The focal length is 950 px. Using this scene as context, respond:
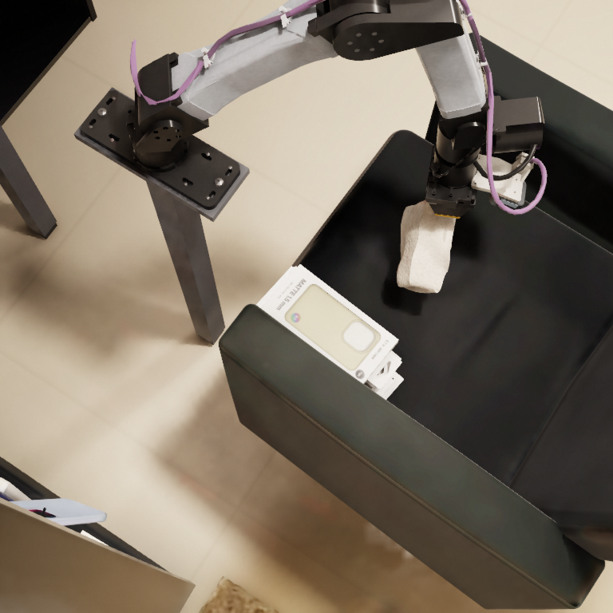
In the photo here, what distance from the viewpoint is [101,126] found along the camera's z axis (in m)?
1.177

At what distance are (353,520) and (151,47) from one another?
1125 mm

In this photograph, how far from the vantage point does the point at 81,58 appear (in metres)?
2.110

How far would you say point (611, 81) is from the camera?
211.3 centimetres

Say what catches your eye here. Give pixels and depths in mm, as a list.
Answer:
- black armchair (339,425): 1196 mm

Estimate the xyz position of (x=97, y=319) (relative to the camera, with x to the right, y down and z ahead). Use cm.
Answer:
(-42.1, 2.7, 191.8)

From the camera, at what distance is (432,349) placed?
143.5cm

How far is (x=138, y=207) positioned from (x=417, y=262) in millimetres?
842

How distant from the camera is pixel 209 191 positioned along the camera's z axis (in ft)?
3.776

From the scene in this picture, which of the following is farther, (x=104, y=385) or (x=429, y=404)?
(x=104, y=385)

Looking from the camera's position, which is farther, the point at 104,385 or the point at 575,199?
the point at 104,385

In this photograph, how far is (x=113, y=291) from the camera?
193.7cm

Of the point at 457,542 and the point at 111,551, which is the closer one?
the point at 111,551

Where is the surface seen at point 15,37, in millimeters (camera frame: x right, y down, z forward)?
(-645, -597, 2106)

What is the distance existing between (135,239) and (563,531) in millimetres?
1137

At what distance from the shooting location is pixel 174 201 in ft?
4.114

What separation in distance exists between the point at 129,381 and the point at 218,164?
2.693 feet

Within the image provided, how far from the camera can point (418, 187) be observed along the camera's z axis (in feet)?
4.987
